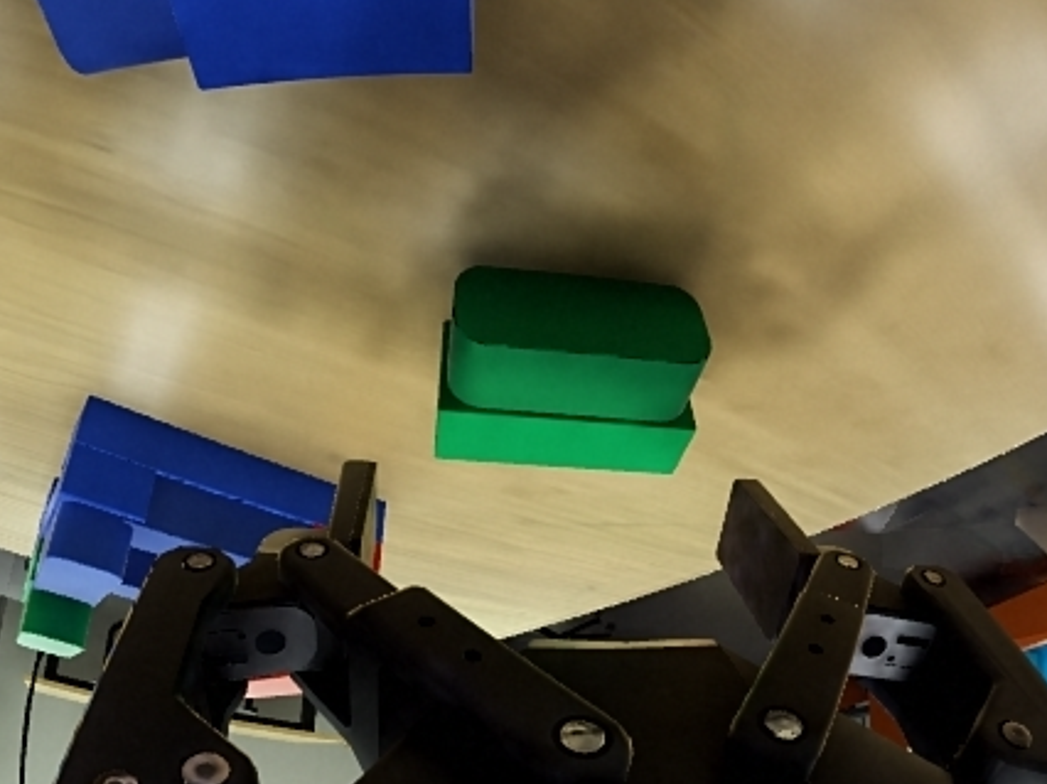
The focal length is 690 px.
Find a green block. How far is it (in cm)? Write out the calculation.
Location: (509, 372)
Endpoints: (440, 360), (697, 381)
Size in pixels = sqrt((697 - 440)**2 + (381 - 360)**2) = 258 px
Real size ~ 6.1 cm
Depth = focal length * real size / size in pixels = 690 * 6.1 / 258 = 16.3 cm
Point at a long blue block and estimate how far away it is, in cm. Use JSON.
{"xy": [74, 546], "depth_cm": 20.2}
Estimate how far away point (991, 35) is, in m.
0.084
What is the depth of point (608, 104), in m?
0.116
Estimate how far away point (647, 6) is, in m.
0.097
